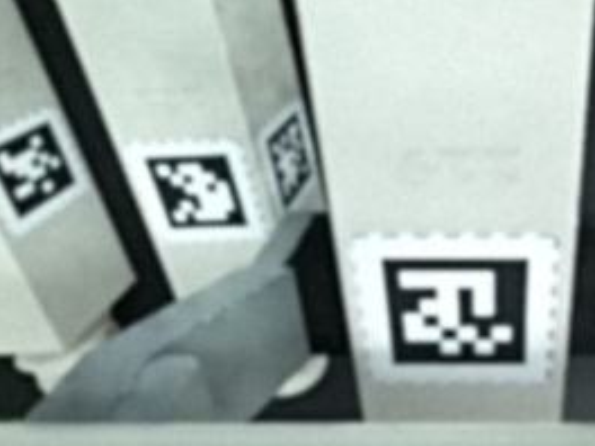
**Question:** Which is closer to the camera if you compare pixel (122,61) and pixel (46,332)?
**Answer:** Pixel (122,61) sits closer.

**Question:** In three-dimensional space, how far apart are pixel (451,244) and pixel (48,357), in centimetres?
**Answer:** Straight line: 16.0 centimetres.

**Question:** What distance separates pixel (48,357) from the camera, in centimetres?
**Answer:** Around 19.9 centimetres.

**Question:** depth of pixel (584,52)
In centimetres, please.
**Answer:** It's 4.7 centimetres away.

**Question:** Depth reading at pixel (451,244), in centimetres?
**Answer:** 6.6 centimetres.

